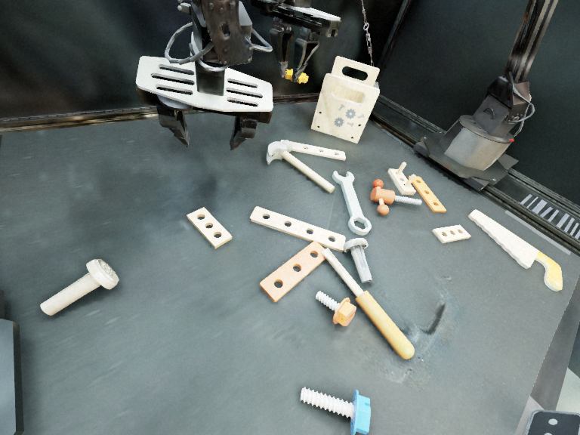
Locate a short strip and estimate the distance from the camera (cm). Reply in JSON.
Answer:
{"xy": [202, 228], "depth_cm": 33.0}

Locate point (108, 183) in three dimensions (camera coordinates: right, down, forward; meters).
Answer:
(-0.279, -0.053, 0.360)

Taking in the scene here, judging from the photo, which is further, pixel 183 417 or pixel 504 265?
pixel 504 265

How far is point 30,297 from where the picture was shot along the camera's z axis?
24.0 cm

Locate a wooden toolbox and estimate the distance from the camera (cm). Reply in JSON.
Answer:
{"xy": [338, 106], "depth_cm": 55.8}

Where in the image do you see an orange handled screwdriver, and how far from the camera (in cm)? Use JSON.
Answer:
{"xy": [367, 299], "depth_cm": 29.1}

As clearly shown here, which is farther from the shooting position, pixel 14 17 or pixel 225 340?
pixel 14 17

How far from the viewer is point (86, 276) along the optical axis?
0.240 meters

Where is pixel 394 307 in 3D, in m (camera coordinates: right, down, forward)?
(0.139, 0.120, 0.313)

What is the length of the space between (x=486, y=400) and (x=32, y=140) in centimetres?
73.4

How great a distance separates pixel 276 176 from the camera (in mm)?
452

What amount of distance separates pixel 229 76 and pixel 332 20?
0.743ft

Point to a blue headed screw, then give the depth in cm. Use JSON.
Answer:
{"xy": [360, 404], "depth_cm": 20.9}

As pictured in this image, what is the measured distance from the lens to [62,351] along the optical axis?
0.216m

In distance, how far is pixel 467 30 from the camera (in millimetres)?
630

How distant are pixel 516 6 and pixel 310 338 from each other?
34.82 inches

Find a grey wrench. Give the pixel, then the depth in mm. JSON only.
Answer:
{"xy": [354, 211], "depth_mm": 411}

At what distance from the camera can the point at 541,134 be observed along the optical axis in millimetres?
626

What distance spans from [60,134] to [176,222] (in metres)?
0.297

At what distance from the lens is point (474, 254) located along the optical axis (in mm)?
412

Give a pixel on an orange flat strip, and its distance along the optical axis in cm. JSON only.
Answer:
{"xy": [310, 262], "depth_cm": 32.7}

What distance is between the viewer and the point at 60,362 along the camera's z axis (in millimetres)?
211

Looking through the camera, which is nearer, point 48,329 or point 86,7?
point 48,329
